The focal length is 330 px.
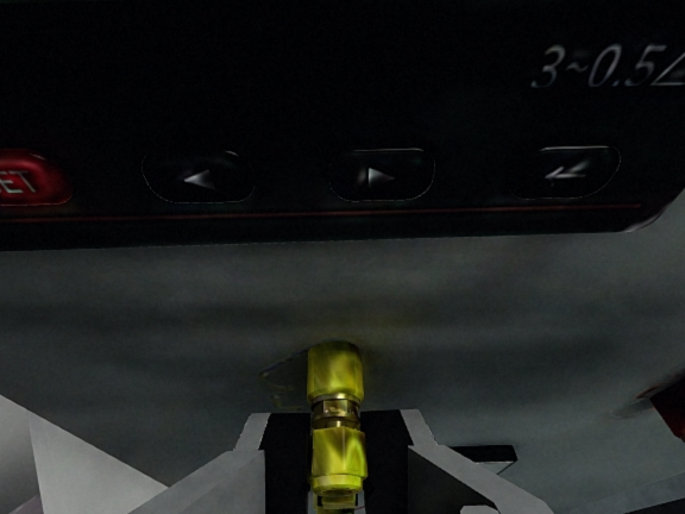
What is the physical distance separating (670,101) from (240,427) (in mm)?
140

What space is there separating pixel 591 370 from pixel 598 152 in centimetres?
9.2

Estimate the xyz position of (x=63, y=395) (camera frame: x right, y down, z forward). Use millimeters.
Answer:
(-84, 42, 100)

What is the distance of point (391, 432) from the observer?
0.236ft

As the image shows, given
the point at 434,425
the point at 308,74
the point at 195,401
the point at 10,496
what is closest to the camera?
the point at 308,74

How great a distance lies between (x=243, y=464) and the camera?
0.06 meters

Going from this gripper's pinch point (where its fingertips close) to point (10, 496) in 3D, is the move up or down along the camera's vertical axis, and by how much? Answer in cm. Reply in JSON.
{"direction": "down", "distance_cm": 67.9}

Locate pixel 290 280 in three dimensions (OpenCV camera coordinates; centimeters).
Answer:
(-1.0, 0.5, 6.6)

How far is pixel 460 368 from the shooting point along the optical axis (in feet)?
0.31

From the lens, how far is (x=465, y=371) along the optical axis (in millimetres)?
97

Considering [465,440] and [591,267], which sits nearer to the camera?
[591,267]

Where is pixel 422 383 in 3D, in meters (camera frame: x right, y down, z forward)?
(0.025, 0.039, 0.102)

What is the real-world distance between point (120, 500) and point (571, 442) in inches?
20.05

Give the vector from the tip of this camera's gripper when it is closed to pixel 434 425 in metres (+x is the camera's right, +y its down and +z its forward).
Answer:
(0.038, 0.019, 0.043)

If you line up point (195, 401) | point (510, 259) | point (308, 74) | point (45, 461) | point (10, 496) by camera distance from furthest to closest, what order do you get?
point (10, 496), point (45, 461), point (195, 401), point (510, 259), point (308, 74)

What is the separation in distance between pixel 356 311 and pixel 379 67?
0.174 ft

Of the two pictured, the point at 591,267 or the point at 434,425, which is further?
the point at 434,425

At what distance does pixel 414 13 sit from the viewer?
0.087ft

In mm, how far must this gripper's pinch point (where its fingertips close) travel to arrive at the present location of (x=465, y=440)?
88

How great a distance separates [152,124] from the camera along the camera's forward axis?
0.03 meters

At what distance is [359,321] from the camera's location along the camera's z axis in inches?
3.02

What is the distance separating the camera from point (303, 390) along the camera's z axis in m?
0.10

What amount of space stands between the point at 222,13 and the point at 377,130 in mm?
16

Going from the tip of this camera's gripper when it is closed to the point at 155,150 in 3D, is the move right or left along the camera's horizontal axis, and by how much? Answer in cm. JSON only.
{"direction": "left", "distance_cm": 1.7}

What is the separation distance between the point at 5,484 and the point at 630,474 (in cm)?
148.9

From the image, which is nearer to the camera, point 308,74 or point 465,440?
point 308,74

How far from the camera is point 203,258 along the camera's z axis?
0.06 metres
